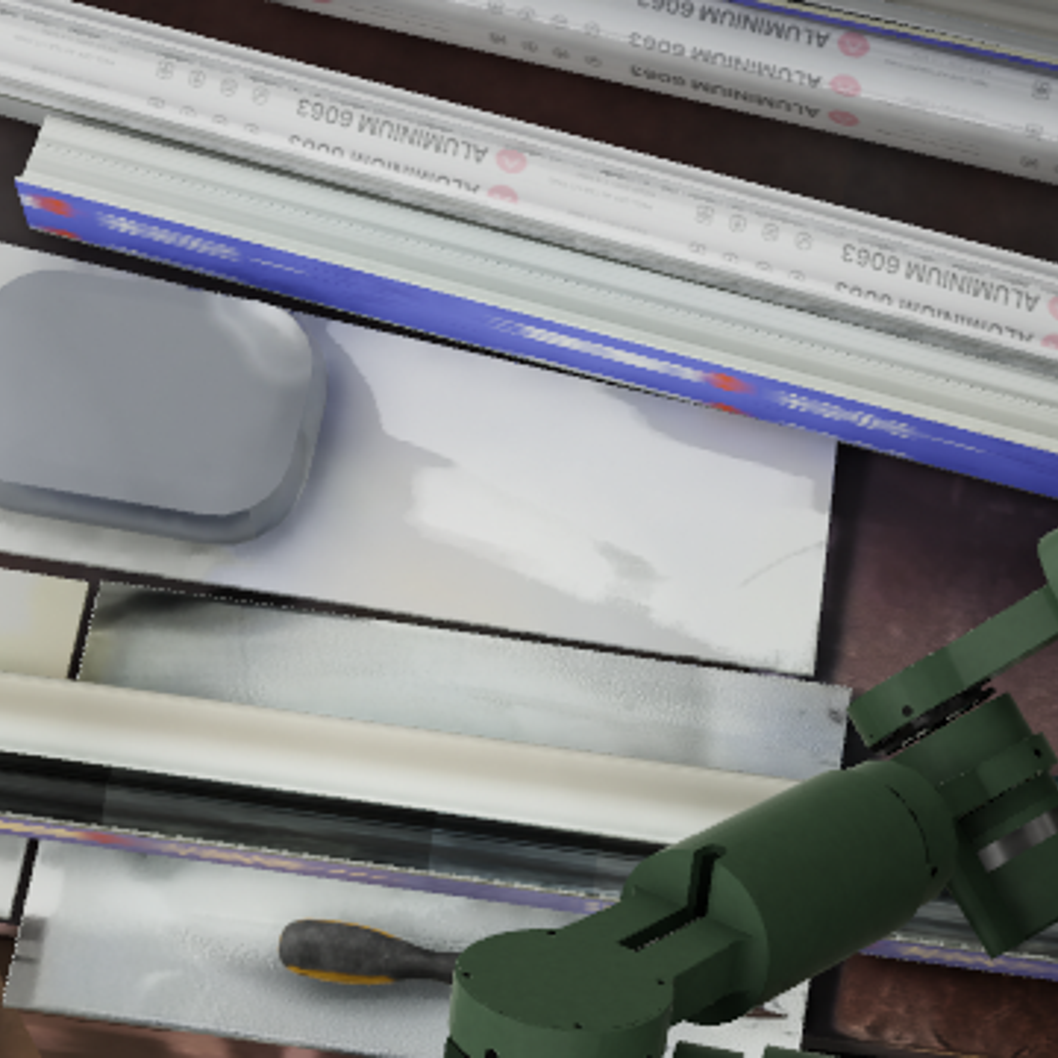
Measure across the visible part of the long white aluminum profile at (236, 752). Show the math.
True size: about 4.1 cm
Edge pixels: (233, 781), (243, 705)
Apparent size = sqrt((243 - 233)^2 + (781 - 705)^2) = 77 px
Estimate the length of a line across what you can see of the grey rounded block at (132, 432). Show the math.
True size: about 14.1 cm
Edge pixels: (117, 528), (157, 285)
Apparent size = sqrt((157 - 117)^2 + (528 - 285)^2) = 246 px
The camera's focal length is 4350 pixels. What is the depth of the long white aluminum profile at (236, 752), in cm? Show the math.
Depth = focal length * true size / apparent size = 4350 * 4.1 / 77 = 231.6 cm
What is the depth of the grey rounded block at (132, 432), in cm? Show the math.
Depth = focal length * true size / apparent size = 4350 * 14.1 / 246 = 249.3 cm
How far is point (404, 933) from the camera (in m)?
2.301
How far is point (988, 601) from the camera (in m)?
2.378
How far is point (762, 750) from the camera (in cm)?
233.8
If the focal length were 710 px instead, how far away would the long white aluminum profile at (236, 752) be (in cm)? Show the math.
Depth = focal length * true size / apparent size = 710 * 4.1 / 77 = 37.8 cm
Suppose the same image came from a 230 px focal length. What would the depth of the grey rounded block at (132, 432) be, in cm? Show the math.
Depth = focal length * true size / apparent size = 230 * 14.1 / 246 = 13.2 cm
